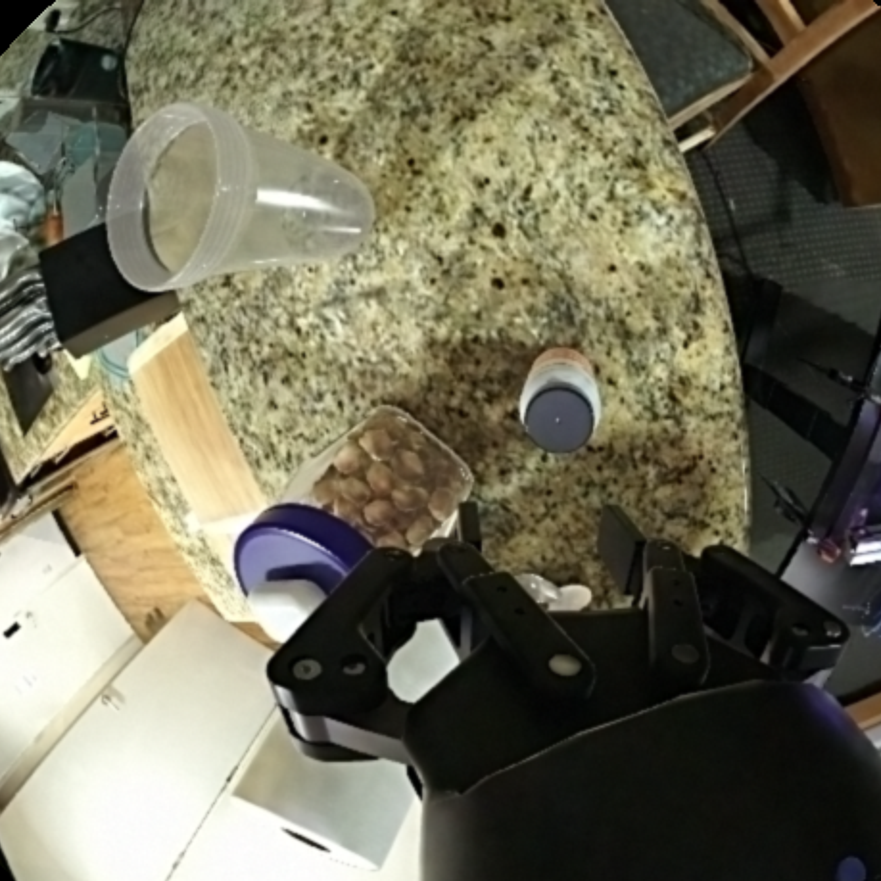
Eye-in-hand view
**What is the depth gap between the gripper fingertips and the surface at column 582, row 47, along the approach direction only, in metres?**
0.123 m or so.

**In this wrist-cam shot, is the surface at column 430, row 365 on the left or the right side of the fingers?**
It's left for the surface at column 430, row 365.

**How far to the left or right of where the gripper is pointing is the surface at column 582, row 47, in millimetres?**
Probably 59 mm to the right.

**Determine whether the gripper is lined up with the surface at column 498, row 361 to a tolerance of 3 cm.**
Nope.

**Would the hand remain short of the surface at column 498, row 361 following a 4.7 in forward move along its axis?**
Yep.

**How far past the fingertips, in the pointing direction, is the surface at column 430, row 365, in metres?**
Estimated 0.192 m.

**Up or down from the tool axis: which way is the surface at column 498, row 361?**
Move up.

